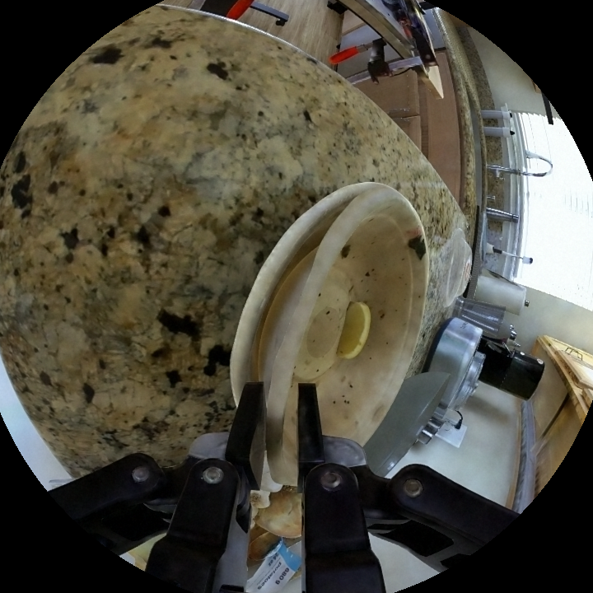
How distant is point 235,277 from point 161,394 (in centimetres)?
10.3

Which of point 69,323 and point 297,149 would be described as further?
point 297,149

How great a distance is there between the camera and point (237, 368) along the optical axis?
0.089 meters

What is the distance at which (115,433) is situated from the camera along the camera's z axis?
0.106m

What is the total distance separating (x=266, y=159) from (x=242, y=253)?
0.066 m

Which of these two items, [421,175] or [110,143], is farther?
[421,175]

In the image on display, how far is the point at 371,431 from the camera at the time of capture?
0.172m

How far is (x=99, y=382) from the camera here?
9.6cm

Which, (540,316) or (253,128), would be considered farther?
(540,316)

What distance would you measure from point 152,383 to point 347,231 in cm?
15.1

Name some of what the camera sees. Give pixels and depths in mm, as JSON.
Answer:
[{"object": "yellow lemon slice", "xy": [361, 327], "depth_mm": 190}, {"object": "clear plastic lid", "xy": [455, 280], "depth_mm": 429}]

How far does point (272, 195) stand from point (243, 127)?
5.2 cm

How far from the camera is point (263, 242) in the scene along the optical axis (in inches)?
5.68

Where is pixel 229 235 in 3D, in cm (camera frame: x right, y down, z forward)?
(-4.2, -3.8, 12.8)

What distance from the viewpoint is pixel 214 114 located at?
9.4 cm

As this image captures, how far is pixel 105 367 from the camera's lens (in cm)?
9.7

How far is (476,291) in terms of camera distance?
859 mm

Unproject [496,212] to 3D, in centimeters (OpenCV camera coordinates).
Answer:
(106.6, -43.8, 75.9)
